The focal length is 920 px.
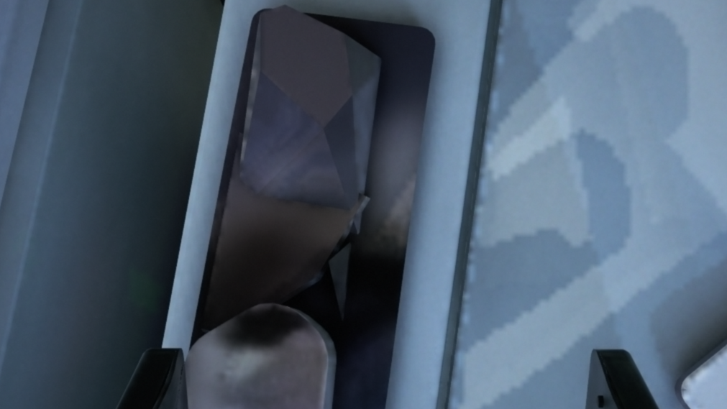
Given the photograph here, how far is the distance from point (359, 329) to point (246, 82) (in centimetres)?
8.2

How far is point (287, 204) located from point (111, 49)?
5.50 inches

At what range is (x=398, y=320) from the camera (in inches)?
10.96

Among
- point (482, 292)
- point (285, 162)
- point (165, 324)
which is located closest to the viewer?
point (285, 162)

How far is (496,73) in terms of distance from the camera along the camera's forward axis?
28.9 cm

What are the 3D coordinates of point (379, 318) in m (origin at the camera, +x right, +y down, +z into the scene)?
(0.005, 0.033, 0.267)

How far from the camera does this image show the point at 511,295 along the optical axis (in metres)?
0.277

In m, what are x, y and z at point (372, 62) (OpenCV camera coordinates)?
(0.003, -0.042, 0.270)

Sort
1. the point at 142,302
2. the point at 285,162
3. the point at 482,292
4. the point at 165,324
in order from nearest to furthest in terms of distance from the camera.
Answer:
the point at 285,162 → the point at 482,292 → the point at 142,302 → the point at 165,324

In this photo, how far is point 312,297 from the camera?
0.269 m

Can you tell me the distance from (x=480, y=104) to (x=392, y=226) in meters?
0.051

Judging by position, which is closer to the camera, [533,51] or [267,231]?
[267,231]

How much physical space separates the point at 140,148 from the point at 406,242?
0.197 meters

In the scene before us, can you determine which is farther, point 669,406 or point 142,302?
point 142,302

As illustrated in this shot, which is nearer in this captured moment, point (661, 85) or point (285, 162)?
point (285, 162)

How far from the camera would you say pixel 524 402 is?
0.891 feet

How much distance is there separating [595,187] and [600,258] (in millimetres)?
22

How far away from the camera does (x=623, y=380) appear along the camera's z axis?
160mm

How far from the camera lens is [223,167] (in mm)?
275

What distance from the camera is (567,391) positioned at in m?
0.271

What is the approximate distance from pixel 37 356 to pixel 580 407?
196 mm

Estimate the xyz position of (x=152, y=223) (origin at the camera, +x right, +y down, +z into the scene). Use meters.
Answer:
(-0.108, 0.010, 0.468)

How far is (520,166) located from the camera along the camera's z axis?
0.283 m
